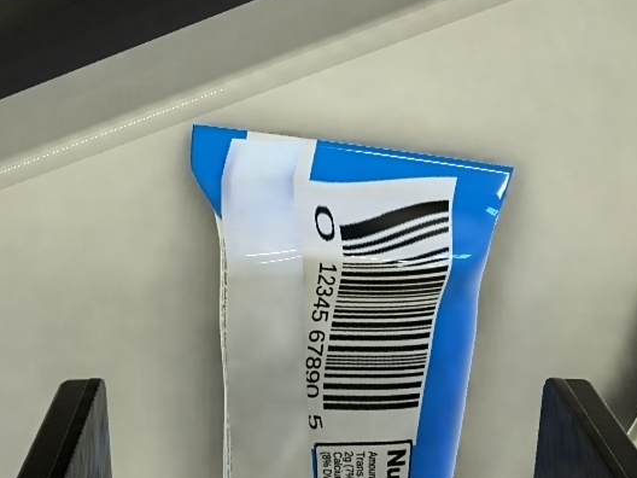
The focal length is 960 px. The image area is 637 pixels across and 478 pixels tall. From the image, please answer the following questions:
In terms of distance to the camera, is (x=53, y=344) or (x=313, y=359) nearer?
(x=313, y=359)

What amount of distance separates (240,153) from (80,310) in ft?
0.14

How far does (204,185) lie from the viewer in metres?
0.15

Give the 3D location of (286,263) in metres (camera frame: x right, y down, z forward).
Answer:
(-0.005, 0.004, 0.139)

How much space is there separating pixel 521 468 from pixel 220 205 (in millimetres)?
86

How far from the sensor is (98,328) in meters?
0.17

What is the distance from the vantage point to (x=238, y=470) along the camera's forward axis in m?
0.15

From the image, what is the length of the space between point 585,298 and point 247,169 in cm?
6.5

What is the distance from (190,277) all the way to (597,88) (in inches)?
2.86

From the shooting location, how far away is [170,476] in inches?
7.36

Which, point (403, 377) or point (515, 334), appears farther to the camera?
point (515, 334)

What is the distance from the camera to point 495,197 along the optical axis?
0.15 meters

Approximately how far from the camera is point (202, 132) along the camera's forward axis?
14.7 cm

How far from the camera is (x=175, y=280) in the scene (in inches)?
6.46

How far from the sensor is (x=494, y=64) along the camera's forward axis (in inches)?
5.75

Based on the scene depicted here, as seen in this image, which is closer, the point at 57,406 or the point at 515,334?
the point at 57,406

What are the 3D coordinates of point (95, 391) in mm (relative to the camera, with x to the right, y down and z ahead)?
(-31, 21, 130)
